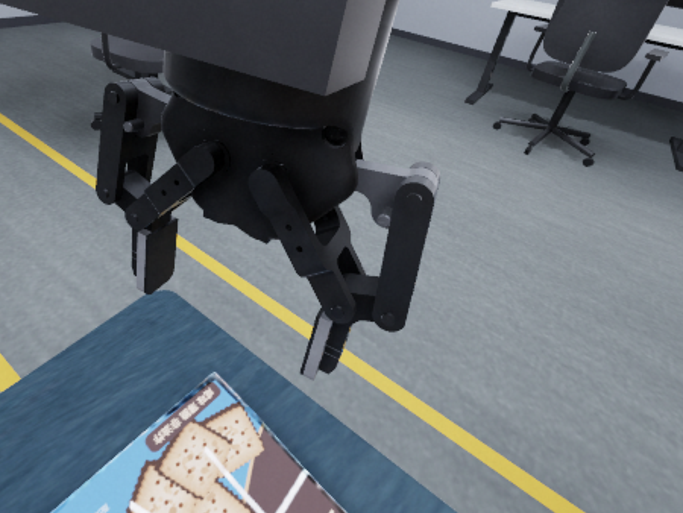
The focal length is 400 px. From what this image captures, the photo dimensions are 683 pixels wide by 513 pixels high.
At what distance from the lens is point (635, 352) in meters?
1.611

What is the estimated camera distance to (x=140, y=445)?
276 millimetres

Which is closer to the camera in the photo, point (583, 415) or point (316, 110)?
point (316, 110)

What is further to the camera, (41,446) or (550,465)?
(550,465)

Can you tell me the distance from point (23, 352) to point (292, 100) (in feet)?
4.318

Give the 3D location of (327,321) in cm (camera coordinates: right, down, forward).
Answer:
(-0.9, 2.4, 16.8)

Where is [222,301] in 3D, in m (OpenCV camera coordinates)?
(-0.416, 0.136, 1.332)

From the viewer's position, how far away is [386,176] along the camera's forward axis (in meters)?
0.139

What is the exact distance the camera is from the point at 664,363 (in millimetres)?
1606

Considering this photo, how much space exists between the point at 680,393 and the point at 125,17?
1.851 meters

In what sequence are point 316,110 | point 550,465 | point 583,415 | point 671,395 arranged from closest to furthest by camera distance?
point 316,110 → point 550,465 → point 583,415 → point 671,395

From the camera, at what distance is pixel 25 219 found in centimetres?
136.9

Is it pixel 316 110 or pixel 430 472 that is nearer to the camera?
pixel 316 110

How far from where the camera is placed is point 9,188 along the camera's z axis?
1.461m

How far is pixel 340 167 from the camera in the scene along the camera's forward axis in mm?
135

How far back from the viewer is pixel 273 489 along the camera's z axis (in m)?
0.282

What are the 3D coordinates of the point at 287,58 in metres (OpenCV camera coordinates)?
(-0.009, -0.031, 0.057)

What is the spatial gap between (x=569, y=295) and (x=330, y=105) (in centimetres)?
186.1

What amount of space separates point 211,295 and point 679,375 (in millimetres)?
1543

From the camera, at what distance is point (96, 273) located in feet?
4.200

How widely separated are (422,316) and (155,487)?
1.291m

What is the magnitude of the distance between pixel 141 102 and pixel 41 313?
1.310 metres

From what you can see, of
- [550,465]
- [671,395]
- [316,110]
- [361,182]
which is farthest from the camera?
[671,395]
